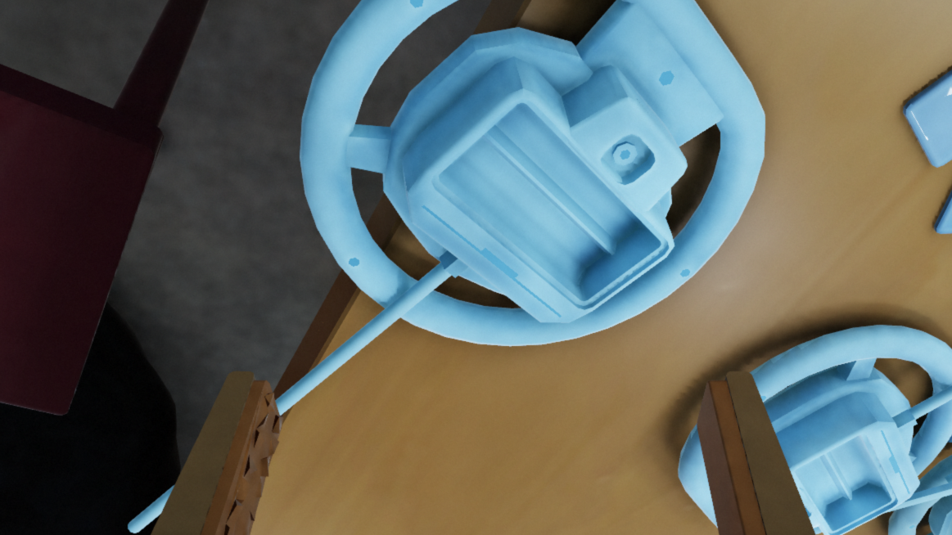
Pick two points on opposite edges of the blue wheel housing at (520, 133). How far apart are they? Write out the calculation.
Physical size ≈ 9.7 cm
Endpoints: (304, 190), (746, 75)
Size in pixels = √((746 - 304)² + (190 - 75)²) = 457 px
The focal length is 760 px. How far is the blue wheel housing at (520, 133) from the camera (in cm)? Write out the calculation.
Depth = focal length × physical size / size in pixels = 760 × 9.7 / 457 = 16.1 cm
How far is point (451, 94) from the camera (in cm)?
15.3
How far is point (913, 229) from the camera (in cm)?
21.8
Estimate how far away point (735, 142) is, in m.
0.17
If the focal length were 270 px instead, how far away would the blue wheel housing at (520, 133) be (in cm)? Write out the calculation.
Depth = focal length × physical size / size in pixels = 270 × 9.7 / 457 = 5.7 cm
